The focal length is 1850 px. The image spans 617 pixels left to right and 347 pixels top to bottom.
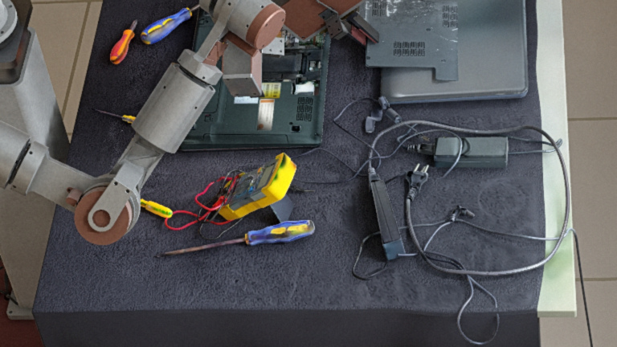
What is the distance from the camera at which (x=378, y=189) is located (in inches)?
111.14

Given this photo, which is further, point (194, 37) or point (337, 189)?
point (194, 37)

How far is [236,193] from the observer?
2.837 metres

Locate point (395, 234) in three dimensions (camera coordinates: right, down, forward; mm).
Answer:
(130, 90, 2745)

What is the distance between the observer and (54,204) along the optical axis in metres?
3.151

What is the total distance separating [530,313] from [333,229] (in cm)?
34.0

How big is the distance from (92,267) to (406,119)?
0.559 m

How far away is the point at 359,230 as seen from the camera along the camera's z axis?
9.242 ft

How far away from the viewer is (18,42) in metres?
2.930

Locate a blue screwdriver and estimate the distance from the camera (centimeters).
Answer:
(269, 237), 280.3 centimeters

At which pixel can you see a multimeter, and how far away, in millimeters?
(251, 195), 2790 millimeters

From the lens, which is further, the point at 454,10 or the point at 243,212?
the point at 454,10

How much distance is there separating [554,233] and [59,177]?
29.87 inches

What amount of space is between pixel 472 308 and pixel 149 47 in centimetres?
81.3

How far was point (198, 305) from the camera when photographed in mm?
2753

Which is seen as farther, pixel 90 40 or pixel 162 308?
pixel 90 40

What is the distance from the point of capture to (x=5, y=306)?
338.9cm

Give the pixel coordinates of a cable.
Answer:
(457, 210)

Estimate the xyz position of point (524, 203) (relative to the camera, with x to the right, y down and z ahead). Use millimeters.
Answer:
(329, 46, 2816)

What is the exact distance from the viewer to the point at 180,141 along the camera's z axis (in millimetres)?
2556

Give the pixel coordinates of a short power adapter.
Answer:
[487,147]
